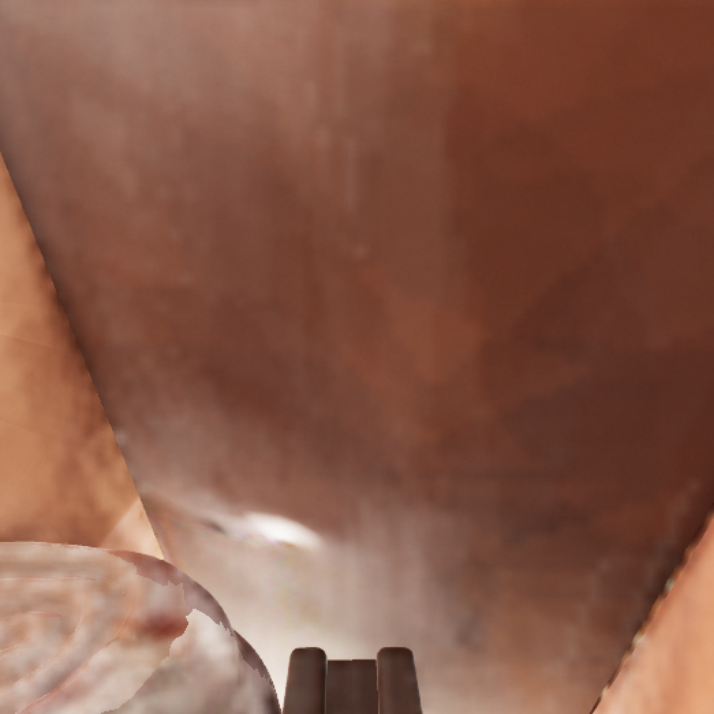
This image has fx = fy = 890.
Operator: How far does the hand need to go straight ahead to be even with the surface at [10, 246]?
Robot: 2.8 cm
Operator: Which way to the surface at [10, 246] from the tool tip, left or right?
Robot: left
